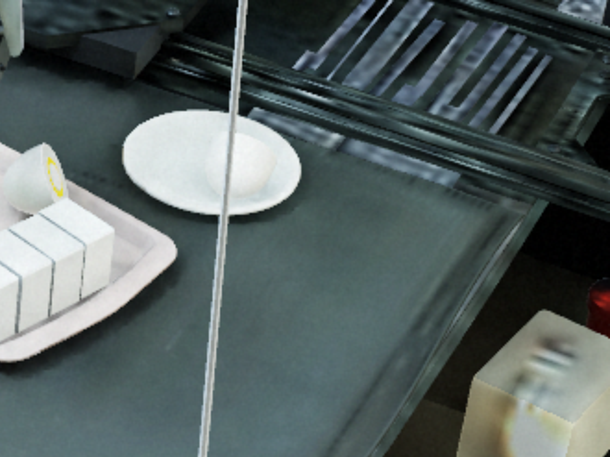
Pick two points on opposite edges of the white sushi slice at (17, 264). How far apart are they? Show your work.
True span ~ 5.1 cm
Endpoints: (1, 231), (44, 319)
Apparent span = sqrt((44 - 1)**2 + (319 - 231)**2) = 98 px
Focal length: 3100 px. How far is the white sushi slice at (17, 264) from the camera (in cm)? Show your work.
Depth = focal length * true span / apparent span = 3100 * 5.1 / 98 = 161.3 cm
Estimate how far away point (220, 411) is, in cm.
156.3
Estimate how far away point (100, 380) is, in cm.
157.4
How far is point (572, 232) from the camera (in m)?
2.02
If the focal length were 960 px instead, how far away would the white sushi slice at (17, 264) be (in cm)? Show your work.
Depth = focal length * true span / apparent span = 960 * 5.1 / 98 = 50.0 cm
